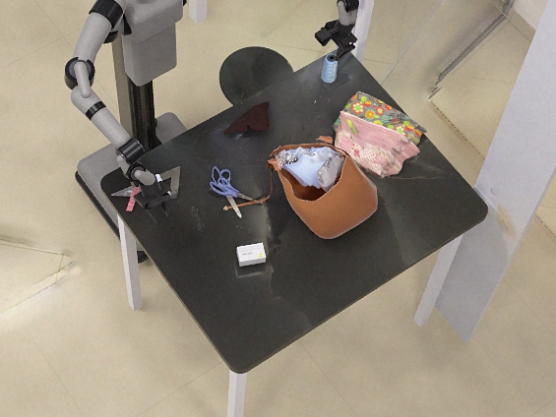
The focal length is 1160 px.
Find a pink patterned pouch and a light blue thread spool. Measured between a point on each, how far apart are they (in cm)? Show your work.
Pink patterned pouch: pixel (375, 152), depth ≈ 376.7 cm
Light blue thread spool: pixel (329, 62), depth ≈ 389.4 cm
Offset across the image ≈ 33.8 cm
Depth offset = 389.4 − 376.7 = 12.7 cm
Total distance = √(offset across the image² + depth offset²) = √(33.8² + 12.7²) = 36.1 cm
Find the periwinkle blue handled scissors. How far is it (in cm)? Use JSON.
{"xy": [229, 191], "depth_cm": 372.9}
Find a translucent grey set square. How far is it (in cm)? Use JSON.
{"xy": [172, 173], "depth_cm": 377.8}
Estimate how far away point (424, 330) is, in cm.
453.4
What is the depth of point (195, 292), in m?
3.567
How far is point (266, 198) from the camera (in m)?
3.719
